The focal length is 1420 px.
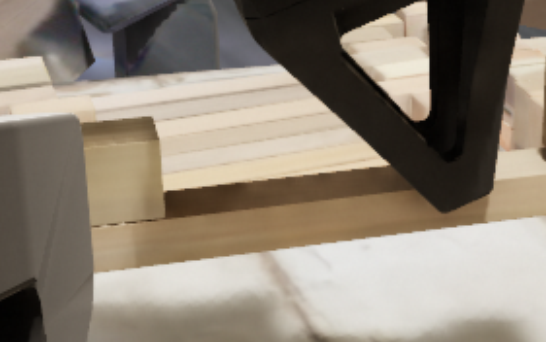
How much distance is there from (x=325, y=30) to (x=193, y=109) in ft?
0.99

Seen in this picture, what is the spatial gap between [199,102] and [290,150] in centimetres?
6.6

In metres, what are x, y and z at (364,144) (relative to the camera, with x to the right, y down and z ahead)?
(0.036, -0.010, 0.564)

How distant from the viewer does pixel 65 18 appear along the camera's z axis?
104.7 centimetres

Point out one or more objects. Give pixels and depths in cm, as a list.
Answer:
- wooden slat (366,206): 34.6 cm

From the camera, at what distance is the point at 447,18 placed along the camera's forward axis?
349 millimetres

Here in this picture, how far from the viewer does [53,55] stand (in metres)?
1.03

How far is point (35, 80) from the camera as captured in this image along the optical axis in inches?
22.54

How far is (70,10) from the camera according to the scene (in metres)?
1.05

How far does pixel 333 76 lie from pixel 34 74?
0.29 metres

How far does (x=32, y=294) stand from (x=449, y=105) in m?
0.28

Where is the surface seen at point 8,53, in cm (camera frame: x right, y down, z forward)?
(-17.9, -8.0, 97.6)

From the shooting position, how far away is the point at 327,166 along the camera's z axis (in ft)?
1.79

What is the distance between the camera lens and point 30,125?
0.08m

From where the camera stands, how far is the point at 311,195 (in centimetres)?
34.6
